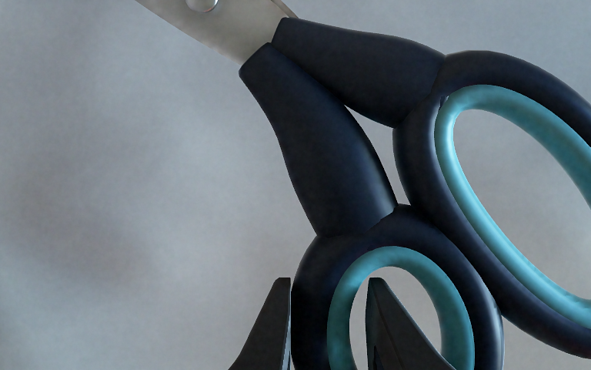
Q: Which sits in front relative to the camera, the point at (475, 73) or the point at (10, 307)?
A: the point at (475, 73)
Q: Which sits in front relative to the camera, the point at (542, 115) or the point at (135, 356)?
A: the point at (542, 115)
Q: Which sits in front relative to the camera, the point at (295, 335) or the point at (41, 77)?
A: the point at (295, 335)
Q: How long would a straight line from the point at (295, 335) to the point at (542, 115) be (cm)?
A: ~7.0 centimetres
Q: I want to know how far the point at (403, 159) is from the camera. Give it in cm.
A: ~12.6 centimetres
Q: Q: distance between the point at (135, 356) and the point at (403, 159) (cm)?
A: ~24.7 centimetres
